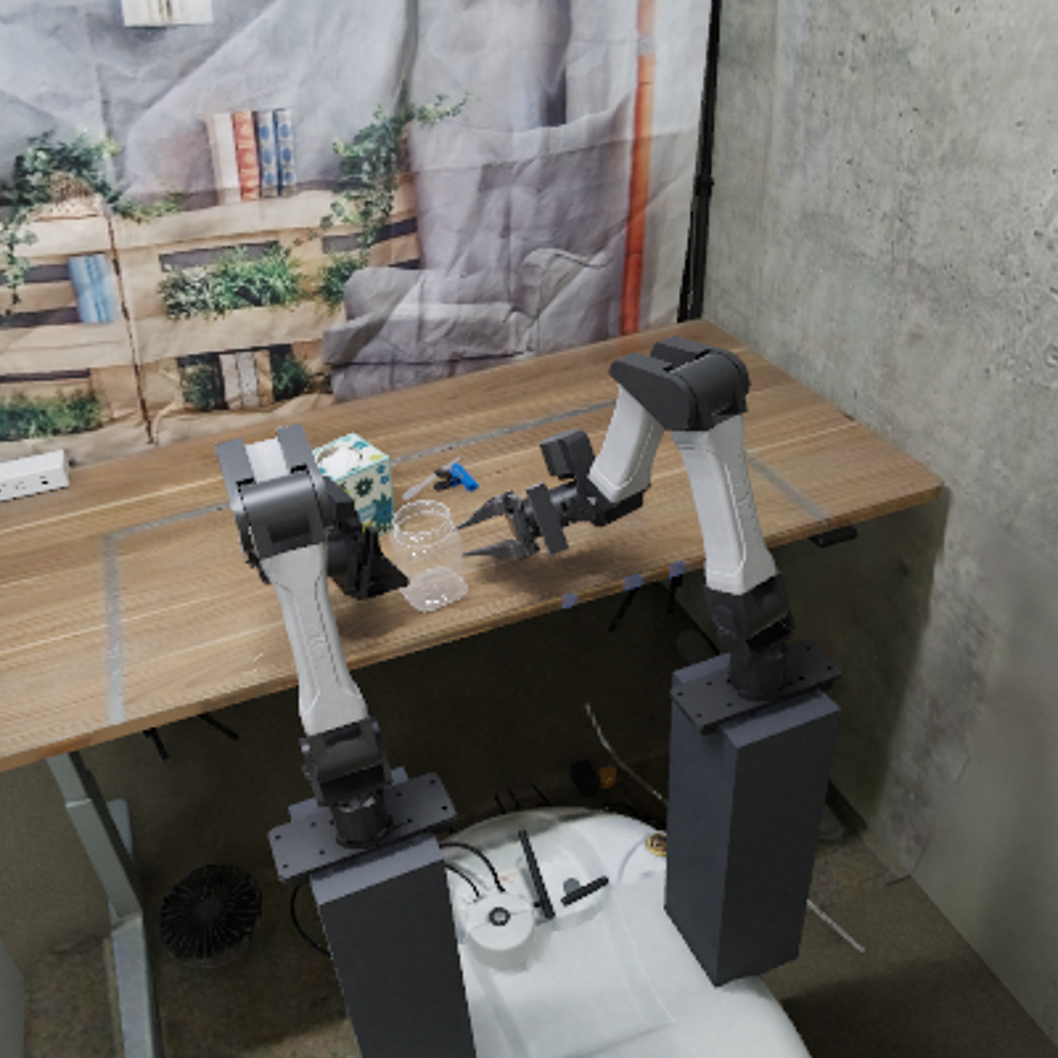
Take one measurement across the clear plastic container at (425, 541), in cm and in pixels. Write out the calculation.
Actual size: about 14.7 cm
Opposite edges: (416, 503), (440, 605)
Size in the image = sqrt((440 - 416)^2 + (605 - 503)^2) = 105 px
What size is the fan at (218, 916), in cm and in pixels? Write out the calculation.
Actual size: about 21.9 cm
Opposite edges: (158, 916), (263, 916)
Size in the image = 263 - 158 = 105 px
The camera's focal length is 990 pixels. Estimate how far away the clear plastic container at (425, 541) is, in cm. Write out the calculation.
Depth = focal length * actual size / size in the image = 990 * 14.7 / 105 = 138.6 cm
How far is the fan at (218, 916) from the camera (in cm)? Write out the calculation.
Depth = focal length * actual size / size in the image = 990 * 21.9 / 105 = 206.5 cm
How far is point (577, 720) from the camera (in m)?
2.351
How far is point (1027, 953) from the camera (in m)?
1.650
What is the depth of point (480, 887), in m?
1.632
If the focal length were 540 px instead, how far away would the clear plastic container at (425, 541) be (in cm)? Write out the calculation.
Depth = focal length * actual size / size in the image = 540 * 14.7 / 105 = 75.6 cm
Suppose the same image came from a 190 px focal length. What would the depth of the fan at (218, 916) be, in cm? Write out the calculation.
Depth = focal length * actual size / size in the image = 190 * 21.9 / 105 = 39.6 cm
